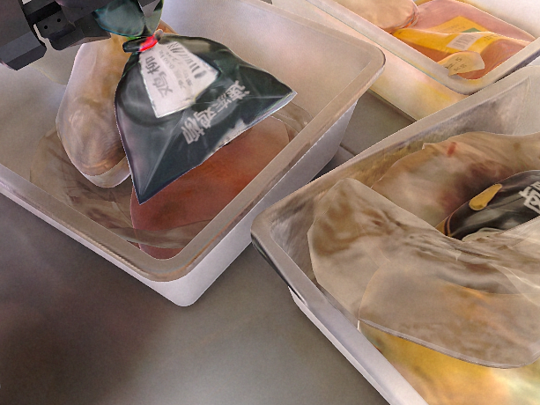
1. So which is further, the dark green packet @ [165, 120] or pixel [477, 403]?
the dark green packet @ [165, 120]
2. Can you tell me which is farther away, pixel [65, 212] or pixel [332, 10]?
pixel [332, 10]
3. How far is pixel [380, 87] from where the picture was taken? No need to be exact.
90 cm
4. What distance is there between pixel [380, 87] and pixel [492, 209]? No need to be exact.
37 cm
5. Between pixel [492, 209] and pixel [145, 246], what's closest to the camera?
pixel [492, 209]
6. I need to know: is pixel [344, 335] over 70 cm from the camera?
nope
